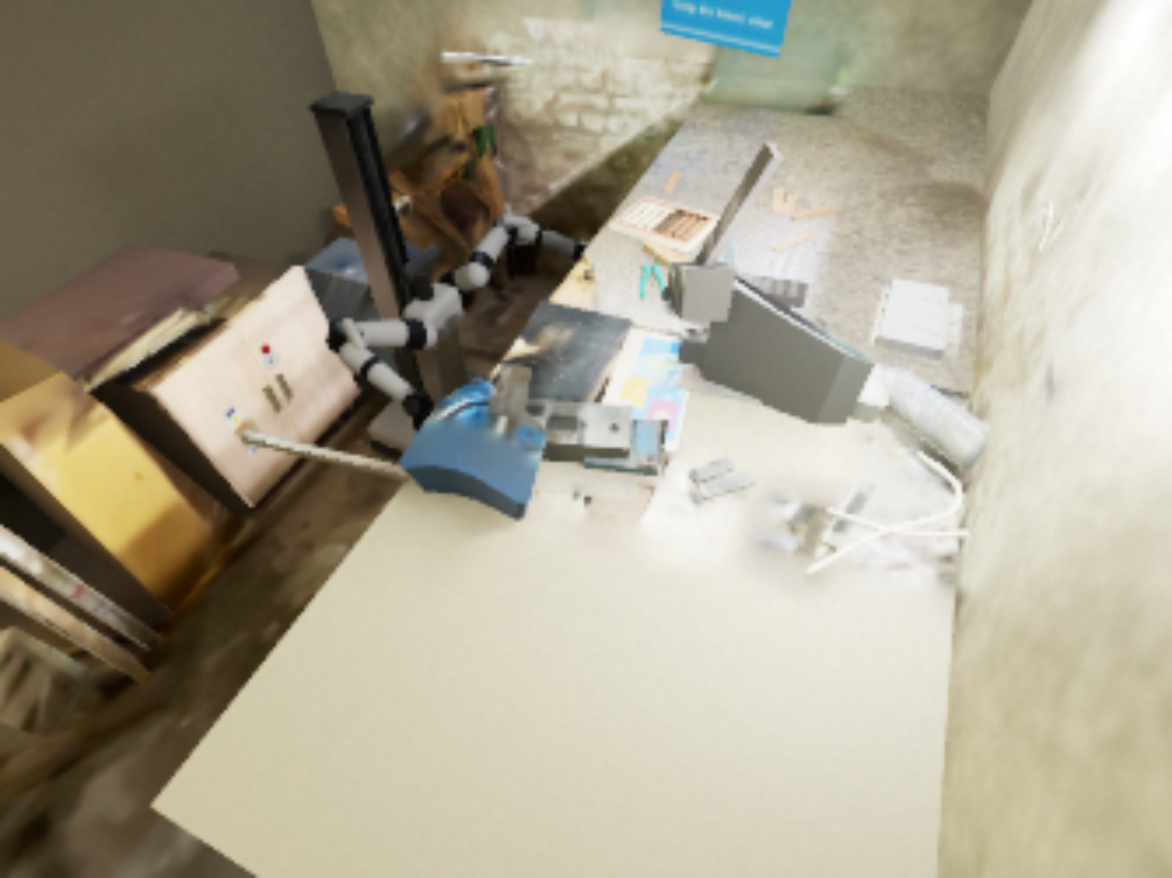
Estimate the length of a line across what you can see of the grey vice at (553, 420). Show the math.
Real size ≈ 32.6 cm
Edges: (493, 398), (660, 461)
Size in the image = √((660 - 493)² + (461 - 398)²) = 178 px
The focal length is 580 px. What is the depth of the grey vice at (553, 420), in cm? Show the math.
Distance from the camera = focal length × real size / size in the image = 580 × 32.6 / 178 = 106.2 cm
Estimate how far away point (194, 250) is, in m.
2.33
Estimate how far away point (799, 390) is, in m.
1.07
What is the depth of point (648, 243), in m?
1.46
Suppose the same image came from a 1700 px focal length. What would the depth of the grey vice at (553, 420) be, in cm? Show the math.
Distance from the camera = focal length × real size / size in the image = 1700 × 32.6 / 178 = 311.3 cm
